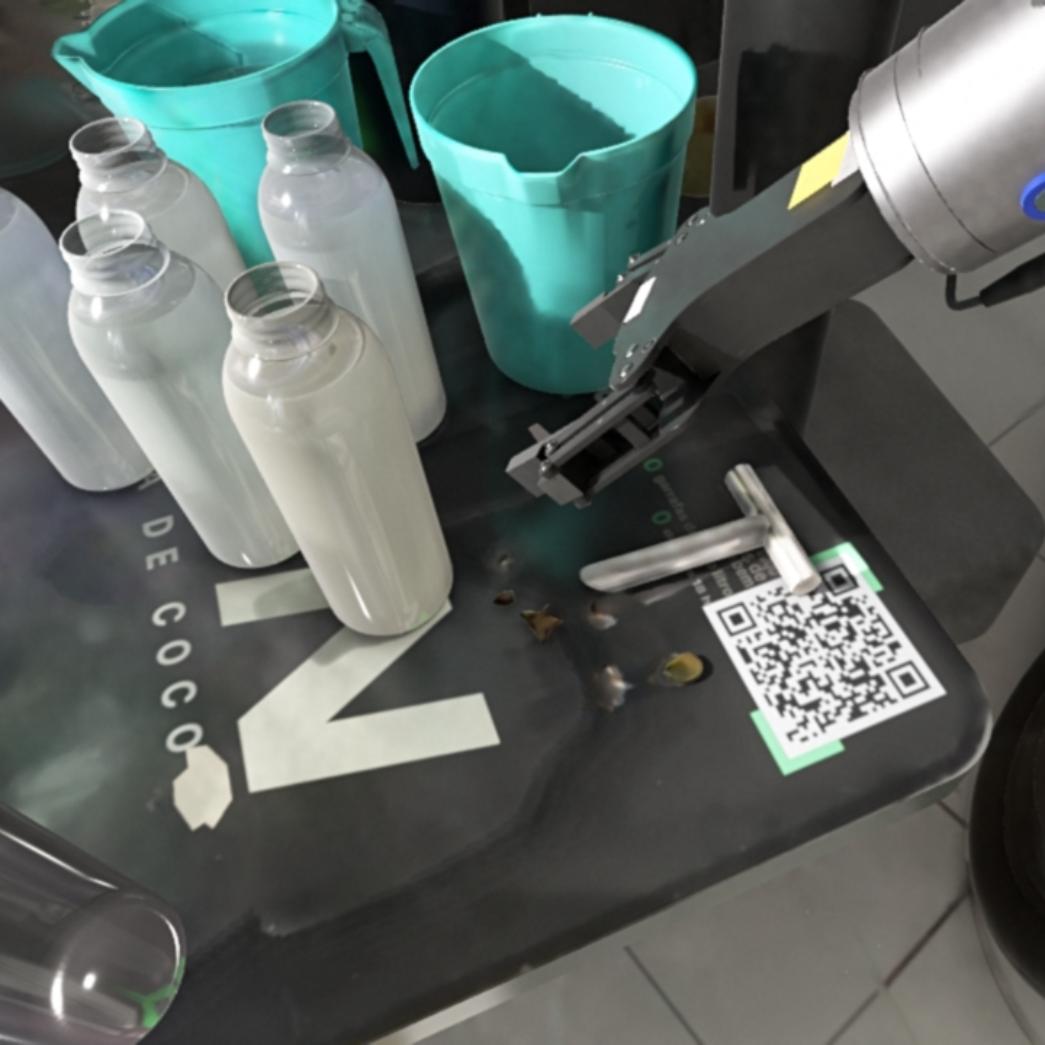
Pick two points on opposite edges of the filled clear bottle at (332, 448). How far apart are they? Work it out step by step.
Actual span ~ 6.6 cm
Opposite edges: (265, 482), (406, 411)
Span in pixels = sqrt((406 - 265)**2 + (482 - 411)**2) = 158 px
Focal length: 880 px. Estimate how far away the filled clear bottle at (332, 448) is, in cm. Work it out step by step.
Distance from the camera = focal length * actual span / span in pixels = 880 * 6.6 / 158 = 36.8 cm
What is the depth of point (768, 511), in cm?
49.2
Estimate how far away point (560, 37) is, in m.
0.526
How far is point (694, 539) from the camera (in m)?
0.483
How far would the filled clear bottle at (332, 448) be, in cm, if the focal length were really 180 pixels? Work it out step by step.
Distance from the camera = focal length * actual span / span in pixels = 180 * 6.6 / 158 = 7.5 cm
